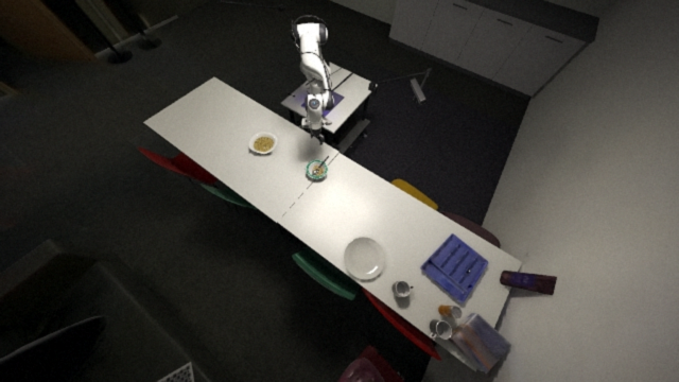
<question>What's the as-the-crow-flies distance from the dark maroon packet located at <550, 282> to the blue tray located at <448, 268> in metres? Leave out the unit.</question>
<answer>0.49</answer>
<question>Tell me if the dark maroon packet located at <550, 282> is beyond 0.6 metres from the camera. Reply YES or NO.</question>
<answer>YES.</answer>
<question>the box located at <492, 344> or the spot at pixel <247, 150> nearer to camera</question>
<answer>box located at <492, 344></answer>
<question>What's the distance to the large white plate located at <357, 255> from the camera position in metres? Leave out the unit.</question>
<answer>1.38</answer>
